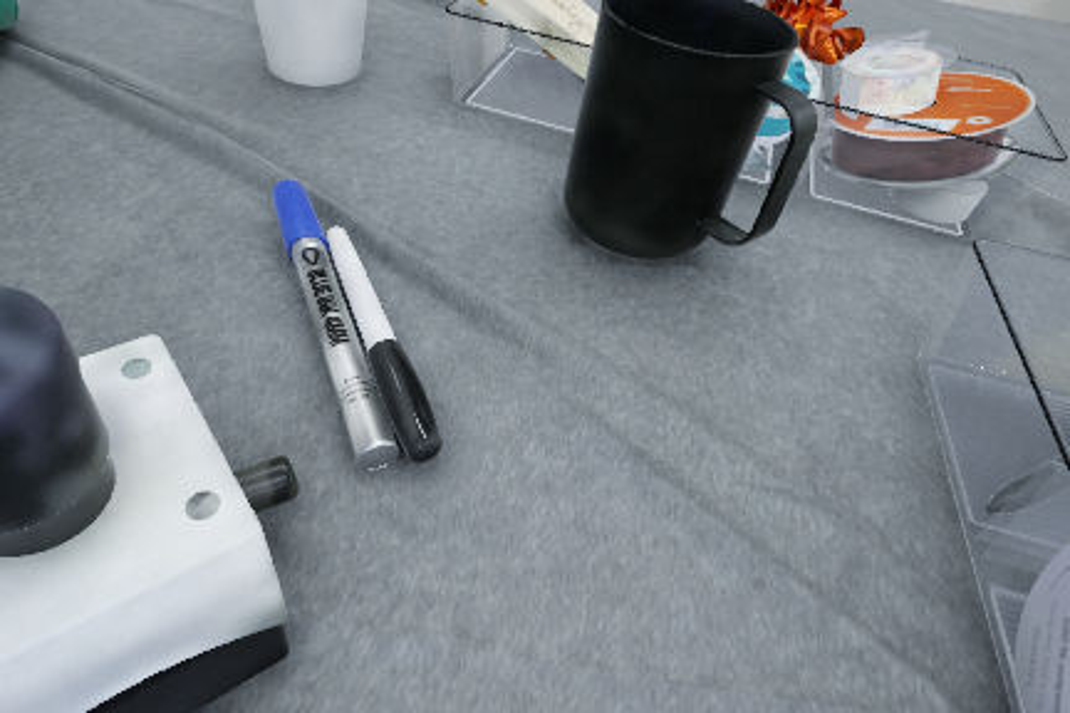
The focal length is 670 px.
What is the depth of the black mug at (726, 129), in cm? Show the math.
Real size ≈ 10.0 cm
Edges: (574, 129), (816, 129)
Size in pixels = 816 - 574 = 242 px
Depth = focal length × real size / size in pixels = 670 × 10.0 / 242 = 27.7 cm
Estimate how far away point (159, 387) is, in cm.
16.7
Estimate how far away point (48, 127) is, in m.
0.360
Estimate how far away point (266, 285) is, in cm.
28.8
